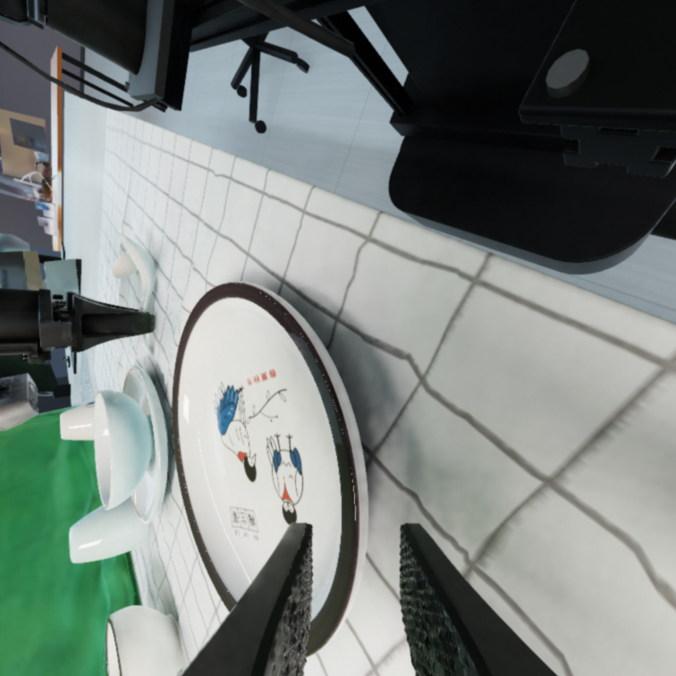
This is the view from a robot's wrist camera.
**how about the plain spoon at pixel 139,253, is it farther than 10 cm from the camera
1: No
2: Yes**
2

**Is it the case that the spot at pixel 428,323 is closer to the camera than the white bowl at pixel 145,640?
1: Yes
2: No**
1

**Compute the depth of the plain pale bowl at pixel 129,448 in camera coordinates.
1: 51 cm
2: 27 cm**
2

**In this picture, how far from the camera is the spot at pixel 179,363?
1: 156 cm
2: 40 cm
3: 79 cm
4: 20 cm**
4

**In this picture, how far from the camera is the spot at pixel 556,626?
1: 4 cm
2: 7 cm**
2

